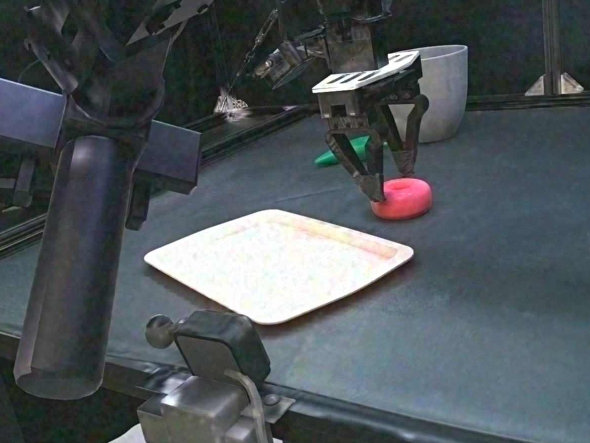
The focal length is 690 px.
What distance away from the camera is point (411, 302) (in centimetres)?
49.2

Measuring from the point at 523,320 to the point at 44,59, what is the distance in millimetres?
326

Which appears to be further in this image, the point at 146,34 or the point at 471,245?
the point at 471,245

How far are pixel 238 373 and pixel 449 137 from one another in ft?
1.98

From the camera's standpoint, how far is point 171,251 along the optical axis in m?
0.65

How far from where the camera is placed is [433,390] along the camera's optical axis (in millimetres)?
387

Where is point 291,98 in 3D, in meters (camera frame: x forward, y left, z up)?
(1.256, 0.006, 0.223)

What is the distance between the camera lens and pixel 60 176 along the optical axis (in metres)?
0.26

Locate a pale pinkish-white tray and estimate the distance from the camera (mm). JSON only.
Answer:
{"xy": [259, 249], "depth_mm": 634}

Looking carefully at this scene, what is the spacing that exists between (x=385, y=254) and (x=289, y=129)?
22.85 inches

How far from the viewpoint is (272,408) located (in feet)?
1.30

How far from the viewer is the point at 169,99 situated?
122.4cm

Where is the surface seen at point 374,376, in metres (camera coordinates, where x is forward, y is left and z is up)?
(0.410, -0.047, -0.092)

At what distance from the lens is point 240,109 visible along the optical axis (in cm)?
129.5

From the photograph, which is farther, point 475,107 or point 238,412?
point 475,107

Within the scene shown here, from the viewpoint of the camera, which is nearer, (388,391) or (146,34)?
(146,34)

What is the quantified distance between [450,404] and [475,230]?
0.26 meters

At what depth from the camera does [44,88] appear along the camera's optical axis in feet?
3.58
